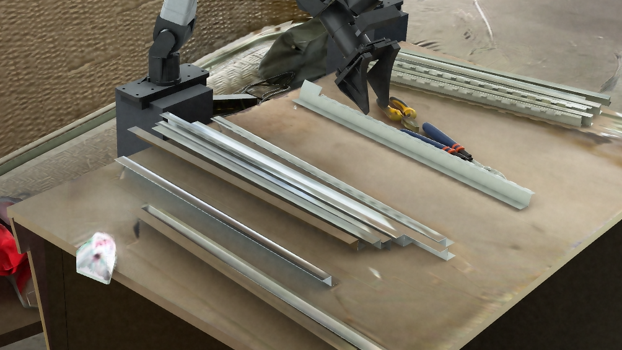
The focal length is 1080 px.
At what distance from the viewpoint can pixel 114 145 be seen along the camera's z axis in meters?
2.88

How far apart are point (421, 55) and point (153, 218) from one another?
911mm

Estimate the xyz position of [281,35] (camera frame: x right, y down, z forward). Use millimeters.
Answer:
(-88, -418, 3237)

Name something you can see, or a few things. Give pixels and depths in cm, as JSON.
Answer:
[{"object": "long thin strip", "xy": [336, 339], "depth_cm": 143.3}, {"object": "long notched metal strip", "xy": [347, 116], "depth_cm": 209.4}]

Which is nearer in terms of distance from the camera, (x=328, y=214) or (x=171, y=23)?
(x=328, y=214)

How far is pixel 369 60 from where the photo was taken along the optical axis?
197.4 cm

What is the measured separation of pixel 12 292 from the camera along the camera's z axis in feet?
7.42

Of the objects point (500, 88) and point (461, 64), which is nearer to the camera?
point (500, 88)

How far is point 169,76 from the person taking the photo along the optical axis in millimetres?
2156

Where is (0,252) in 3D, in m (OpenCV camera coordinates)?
(-0.630, 0.157, 2.192)

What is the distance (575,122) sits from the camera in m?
2.13

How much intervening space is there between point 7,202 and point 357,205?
0.96 metres

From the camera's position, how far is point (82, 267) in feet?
5.19

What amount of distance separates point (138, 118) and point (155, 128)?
0.21m

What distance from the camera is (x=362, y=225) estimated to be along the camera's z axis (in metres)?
1.71

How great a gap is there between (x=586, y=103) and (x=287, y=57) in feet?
3.95

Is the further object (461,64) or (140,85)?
(461,64)

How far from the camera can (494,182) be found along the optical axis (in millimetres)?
1873
